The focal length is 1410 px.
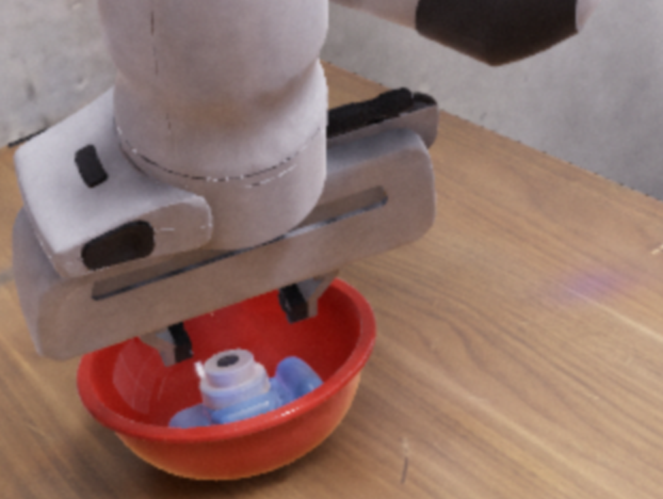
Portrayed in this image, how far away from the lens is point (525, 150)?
3.318 feet

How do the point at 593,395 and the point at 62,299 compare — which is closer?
the point at 62,299

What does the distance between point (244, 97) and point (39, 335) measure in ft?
0.542

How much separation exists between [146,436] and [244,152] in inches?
7.62

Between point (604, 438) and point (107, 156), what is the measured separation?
295mm

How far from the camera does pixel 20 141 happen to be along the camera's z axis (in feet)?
3.916

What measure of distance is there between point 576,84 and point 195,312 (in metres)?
0.944

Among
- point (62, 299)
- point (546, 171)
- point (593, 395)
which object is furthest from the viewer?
point (546, 171)

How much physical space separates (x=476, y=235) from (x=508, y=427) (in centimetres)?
21.0

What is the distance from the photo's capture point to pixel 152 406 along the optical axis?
78.5 cm

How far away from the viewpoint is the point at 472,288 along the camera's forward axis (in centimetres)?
85.8

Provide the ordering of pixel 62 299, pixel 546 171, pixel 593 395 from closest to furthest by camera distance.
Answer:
pixel 62 299
pixel 593 395
pixel 546 171

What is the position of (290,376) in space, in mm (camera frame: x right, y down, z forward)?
(-22, 67, 747)

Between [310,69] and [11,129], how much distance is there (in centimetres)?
70.5

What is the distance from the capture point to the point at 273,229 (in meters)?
0.591

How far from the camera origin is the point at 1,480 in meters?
0.766

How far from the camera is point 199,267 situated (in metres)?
0.633

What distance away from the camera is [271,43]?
1.672 feet

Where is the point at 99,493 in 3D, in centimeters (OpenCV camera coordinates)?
(-12.3, 13.0, 74.1)

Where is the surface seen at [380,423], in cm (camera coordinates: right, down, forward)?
(2.6, 9.3, 75.3)

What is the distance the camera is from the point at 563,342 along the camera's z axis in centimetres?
79.1
